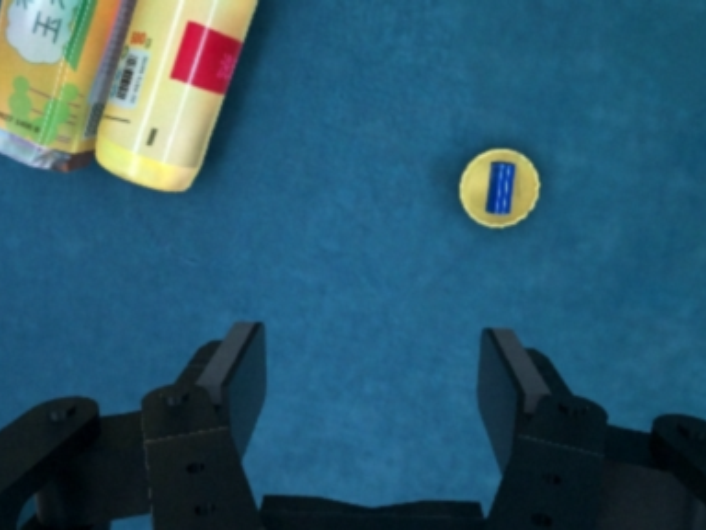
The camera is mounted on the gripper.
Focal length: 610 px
### Estimate how much forward motion is left before the fingertips come level with the small yellow scalloped cup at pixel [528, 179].
23.3 cm

### Which direction, up or down in its own view, must the hand go to point right at the small yellow scalloped cup?
up

### Hey, is the hand aimed at pixel [335, 319] to within about 4.4 cm?
no

### find the forward offset of the yellow bottle near [175, 126] from the fingertips along the approach axis
19.4 cm

### How far is pixel [589, 343] from me, looking through this camera?
40.9 cm

### In the wrist view, how should the gripper be shifted to sit in line with the yellow bottle near [175, 126]?
left: 10.7 cm, up: 4.7 cm

### Which way should I jog the tool to line it up with the small yellow scalloped cup, left or right?
right

